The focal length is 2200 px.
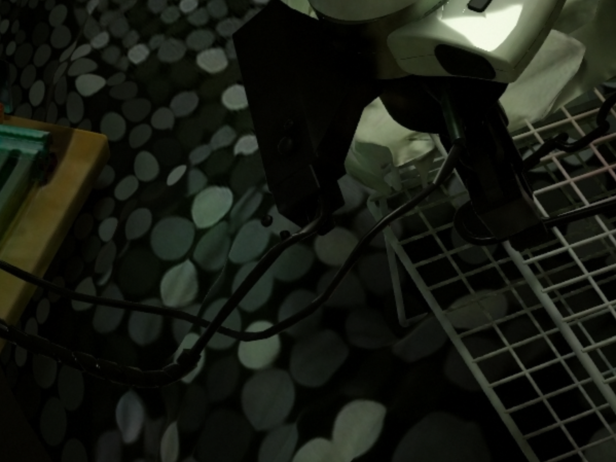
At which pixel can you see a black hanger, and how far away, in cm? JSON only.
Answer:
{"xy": [558, 141], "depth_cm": 142.0}

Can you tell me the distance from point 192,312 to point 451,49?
2.786 ft

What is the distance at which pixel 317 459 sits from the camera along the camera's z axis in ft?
5.73

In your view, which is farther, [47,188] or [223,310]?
[47,188]

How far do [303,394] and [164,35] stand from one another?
45.3 cm

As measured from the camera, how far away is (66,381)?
200.2 centimetres

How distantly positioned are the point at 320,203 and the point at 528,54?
0.13 metres

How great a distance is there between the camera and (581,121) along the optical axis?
1724 millimetres

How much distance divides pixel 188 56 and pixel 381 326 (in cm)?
37.7

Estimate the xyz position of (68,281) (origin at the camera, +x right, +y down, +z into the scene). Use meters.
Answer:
(-0.220, 0.046, 2.023)

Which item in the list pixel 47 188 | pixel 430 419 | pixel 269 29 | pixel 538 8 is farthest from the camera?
pixel 47 188

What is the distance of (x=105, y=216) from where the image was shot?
201.7 centimetres

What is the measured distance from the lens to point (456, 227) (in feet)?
4.51

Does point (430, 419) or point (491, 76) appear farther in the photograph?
point (430, 419)

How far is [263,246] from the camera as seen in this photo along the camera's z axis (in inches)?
74.00

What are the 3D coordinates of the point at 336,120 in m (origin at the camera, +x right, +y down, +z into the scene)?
(0.015, -0.057, 1.143)

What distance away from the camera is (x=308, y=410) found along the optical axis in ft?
5.84

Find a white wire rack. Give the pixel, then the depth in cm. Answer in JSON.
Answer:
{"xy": [393, 240], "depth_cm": 165.6}

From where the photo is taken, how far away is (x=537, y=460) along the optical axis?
1487 millimetres
